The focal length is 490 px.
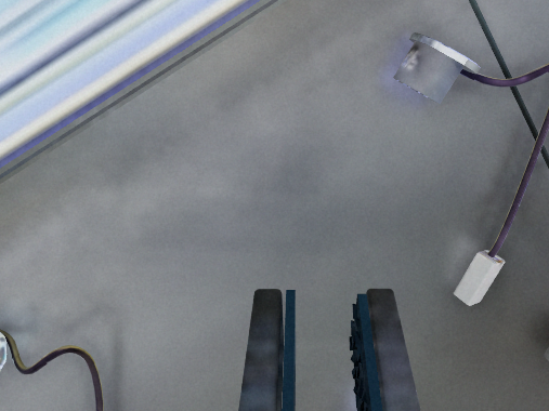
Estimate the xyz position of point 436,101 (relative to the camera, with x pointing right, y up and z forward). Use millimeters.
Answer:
(65, 42, 193)

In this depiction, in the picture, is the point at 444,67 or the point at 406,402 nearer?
the point at 406,402

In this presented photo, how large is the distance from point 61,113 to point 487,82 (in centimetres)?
16.2

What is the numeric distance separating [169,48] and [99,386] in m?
0.19

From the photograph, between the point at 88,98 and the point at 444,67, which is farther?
the point at 444,67

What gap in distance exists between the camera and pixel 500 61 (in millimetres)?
210

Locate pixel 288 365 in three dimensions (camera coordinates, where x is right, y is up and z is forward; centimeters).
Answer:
(0.3, -3.0, 9.4)

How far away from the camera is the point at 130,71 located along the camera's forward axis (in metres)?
0.10

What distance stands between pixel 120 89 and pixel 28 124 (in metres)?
0.02

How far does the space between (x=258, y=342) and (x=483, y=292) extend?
0.16 metres

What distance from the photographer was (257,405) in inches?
3.47

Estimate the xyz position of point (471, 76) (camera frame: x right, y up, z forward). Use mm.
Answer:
(81, 53, 198)

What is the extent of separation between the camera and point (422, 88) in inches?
7.46

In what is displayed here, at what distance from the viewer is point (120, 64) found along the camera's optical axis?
0.312 ft

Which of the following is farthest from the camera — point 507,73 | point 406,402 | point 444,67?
point 507,73

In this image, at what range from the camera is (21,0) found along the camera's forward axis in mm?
92

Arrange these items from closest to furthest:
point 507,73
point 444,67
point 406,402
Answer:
point 406,402 < point 444,67 < point 507,73

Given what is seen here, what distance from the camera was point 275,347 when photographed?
97 millimetres

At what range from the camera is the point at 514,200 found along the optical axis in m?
0.21

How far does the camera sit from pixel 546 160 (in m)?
0.22

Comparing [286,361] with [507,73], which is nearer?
[286,361]

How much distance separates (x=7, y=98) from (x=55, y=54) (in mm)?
13
